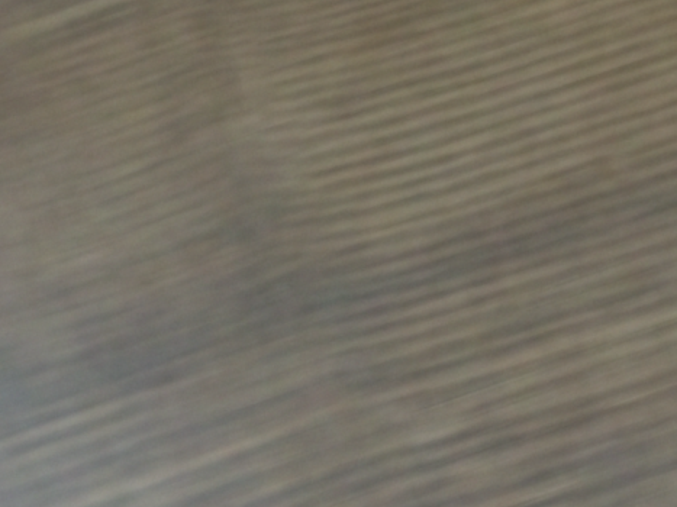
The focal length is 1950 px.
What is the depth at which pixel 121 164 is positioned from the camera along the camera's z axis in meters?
0.261

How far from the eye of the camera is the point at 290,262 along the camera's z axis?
0.842 feet

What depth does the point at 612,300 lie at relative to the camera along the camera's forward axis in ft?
0.836

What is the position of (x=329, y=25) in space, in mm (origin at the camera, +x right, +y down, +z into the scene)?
(-1, -31, 265)

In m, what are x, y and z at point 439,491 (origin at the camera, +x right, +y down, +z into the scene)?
(0.013, 0.030, 0.249)

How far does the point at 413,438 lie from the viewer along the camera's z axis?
0.822 ft

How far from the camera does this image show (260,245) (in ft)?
0.844

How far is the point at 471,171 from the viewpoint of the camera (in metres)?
0.260

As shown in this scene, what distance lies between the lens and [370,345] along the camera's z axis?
9.99 inches

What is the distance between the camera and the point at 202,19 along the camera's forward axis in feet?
0.872

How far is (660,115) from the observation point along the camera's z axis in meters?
0.261

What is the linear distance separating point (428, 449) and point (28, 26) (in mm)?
79

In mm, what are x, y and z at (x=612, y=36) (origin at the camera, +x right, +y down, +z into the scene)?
(37, -29, 264)
